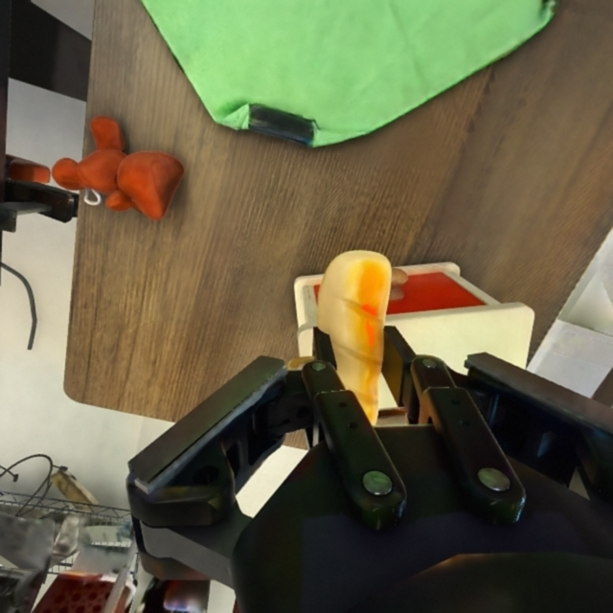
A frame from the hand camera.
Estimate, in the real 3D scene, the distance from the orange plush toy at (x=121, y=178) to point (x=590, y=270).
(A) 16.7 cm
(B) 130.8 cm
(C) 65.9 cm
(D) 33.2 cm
B
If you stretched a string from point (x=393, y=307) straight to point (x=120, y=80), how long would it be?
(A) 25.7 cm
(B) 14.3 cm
A
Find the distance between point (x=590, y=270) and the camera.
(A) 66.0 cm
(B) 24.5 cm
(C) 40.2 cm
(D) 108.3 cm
D
